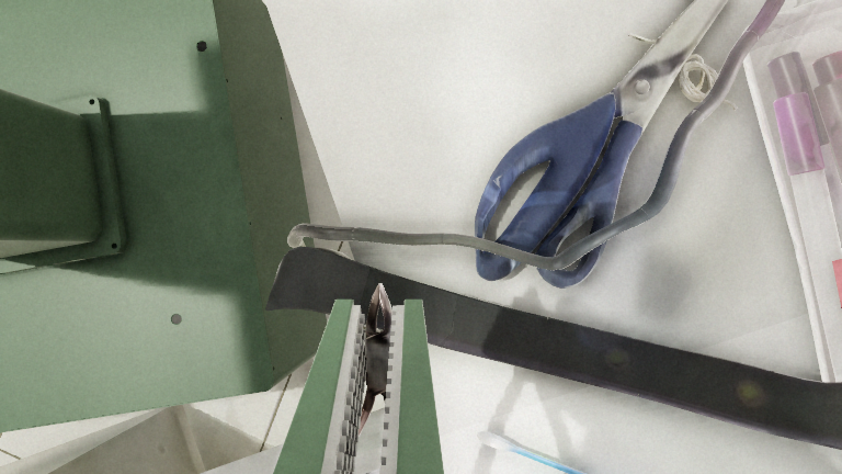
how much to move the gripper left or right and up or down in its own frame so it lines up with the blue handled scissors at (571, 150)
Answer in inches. right 2.6 inches, up 1.1 inches
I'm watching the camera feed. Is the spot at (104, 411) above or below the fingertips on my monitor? below
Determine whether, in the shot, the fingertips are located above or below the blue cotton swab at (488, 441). above
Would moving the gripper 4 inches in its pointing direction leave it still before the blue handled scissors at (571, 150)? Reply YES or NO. NO
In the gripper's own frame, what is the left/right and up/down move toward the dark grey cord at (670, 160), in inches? right 3.6 inches, up 1.3 inches
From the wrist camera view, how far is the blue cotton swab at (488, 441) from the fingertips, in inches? ~3.4 inches
